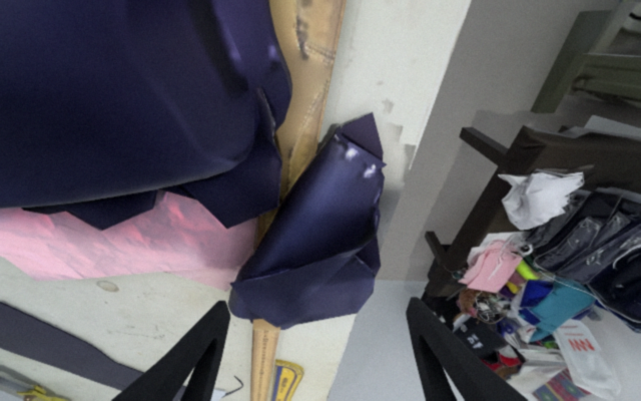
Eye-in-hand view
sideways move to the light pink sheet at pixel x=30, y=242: 7.8 in to the left
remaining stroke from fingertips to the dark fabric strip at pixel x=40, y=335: 2.7 in
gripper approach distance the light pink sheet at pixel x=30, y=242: 1.9 in
